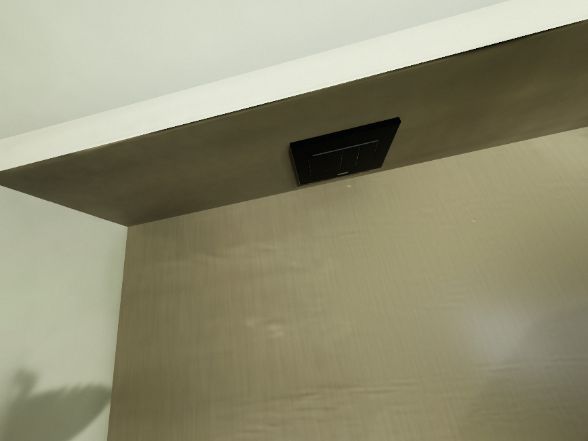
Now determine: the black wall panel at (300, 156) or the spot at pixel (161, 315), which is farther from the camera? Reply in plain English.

It would be the spot at pixel (161, 315).

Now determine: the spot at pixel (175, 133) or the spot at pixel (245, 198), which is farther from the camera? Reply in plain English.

It would be the spot at pixel (245, 198).

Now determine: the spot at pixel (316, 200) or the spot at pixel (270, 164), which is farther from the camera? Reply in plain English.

It would be the spot at pixel (316, 200).

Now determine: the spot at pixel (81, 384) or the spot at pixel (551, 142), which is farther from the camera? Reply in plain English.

It would be the spot at pixel (551, 142).

